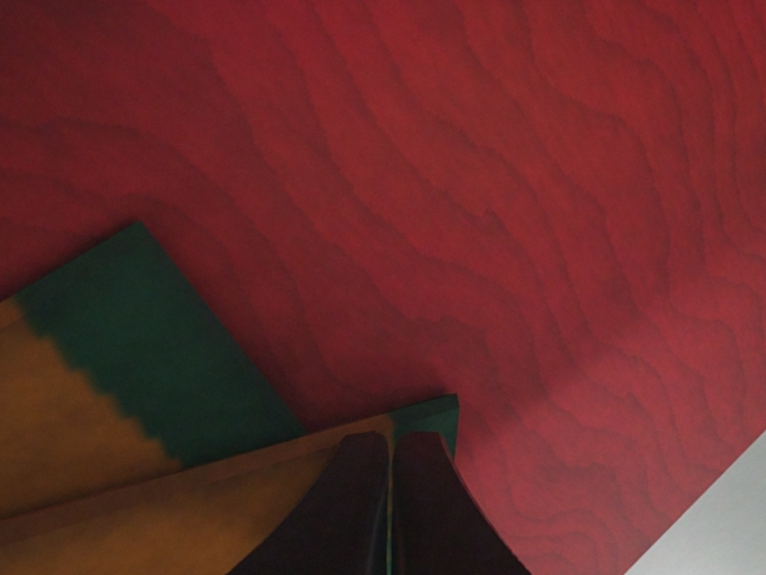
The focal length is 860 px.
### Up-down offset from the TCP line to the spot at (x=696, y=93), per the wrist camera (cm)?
Relative to where the jaws point in the wrist view, the spot at (x=696, y=93) is 5.2 cm up.

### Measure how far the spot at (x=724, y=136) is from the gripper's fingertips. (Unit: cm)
The spot at (x=724, y=136) lies roughly 7.6 cm from the fingertips.

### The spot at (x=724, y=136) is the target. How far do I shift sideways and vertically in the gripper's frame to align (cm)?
Aligning the claw with the spot at (x=724, y=136) in the gripper's frame takes 5.2 cm right and 4.4 cm up.

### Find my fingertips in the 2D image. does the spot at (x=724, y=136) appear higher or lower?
The spot at (x=724, y=136) is higher in the 2D image.

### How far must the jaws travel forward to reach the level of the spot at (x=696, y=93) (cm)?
The remaining forward travel before the fingers are even with the spot at (x=696, y=93) is 2.7 cm.

